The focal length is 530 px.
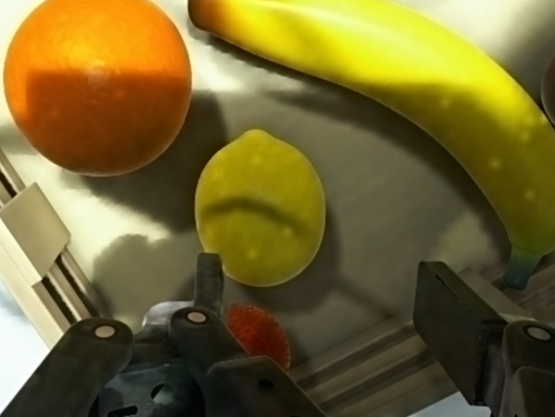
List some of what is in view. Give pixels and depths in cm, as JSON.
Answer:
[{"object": "large orange fruit", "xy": [68, 68], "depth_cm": 15.7}, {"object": "yellow lemon", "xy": [284, 199], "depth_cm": 19.9}, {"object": "yellow banana", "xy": [405, 51], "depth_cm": 20.3}]

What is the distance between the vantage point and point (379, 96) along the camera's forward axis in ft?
0.709

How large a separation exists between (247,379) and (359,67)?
0.144 metres

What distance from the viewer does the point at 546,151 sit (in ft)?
0.719

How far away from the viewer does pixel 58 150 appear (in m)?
0.173

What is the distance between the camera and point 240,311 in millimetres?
244

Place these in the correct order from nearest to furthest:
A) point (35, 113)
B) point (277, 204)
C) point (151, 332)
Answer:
point (151, 332) < point (35, 113) < point (277, 204)

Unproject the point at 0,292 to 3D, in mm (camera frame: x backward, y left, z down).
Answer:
(-249, 136, 42)

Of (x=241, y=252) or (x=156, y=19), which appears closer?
(x=156, y=19)

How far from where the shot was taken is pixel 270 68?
0.764 ft

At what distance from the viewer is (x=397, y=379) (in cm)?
25.2

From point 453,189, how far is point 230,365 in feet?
0.629

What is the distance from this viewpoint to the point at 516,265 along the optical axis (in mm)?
243

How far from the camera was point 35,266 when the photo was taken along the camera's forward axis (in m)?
0.195

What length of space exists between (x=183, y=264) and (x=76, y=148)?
98 millimetres

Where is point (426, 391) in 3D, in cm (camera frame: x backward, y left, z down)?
(-23.2, -5.5, 7.0)

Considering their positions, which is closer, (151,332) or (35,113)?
(151,332)

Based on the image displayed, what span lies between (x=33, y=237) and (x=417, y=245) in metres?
0.173
